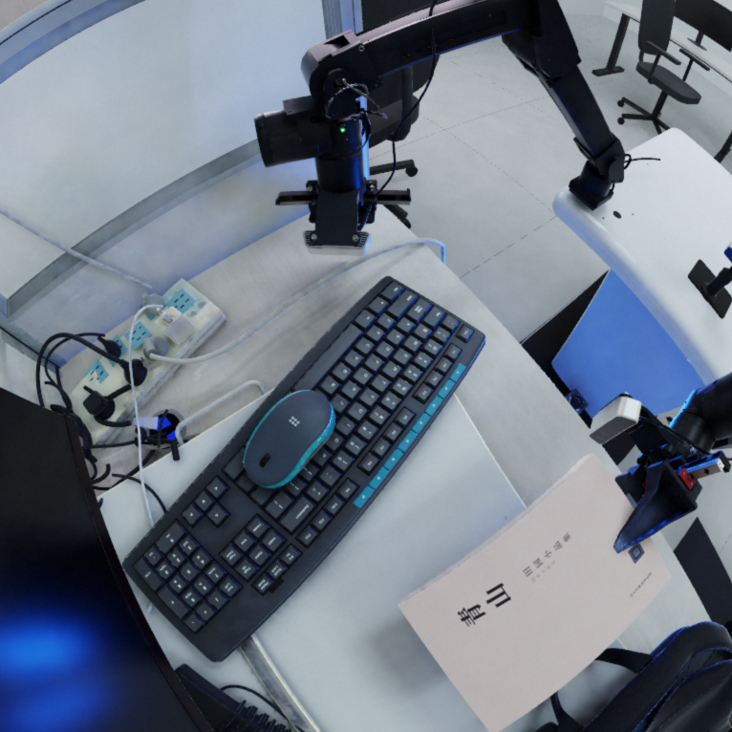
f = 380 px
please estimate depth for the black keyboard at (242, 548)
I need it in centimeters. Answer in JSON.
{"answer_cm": 31.8}
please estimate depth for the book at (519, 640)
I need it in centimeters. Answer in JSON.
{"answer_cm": 23.9}
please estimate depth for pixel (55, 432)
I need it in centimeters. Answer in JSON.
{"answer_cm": 26.6}
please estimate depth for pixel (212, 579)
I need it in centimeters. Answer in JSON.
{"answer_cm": 30.3}
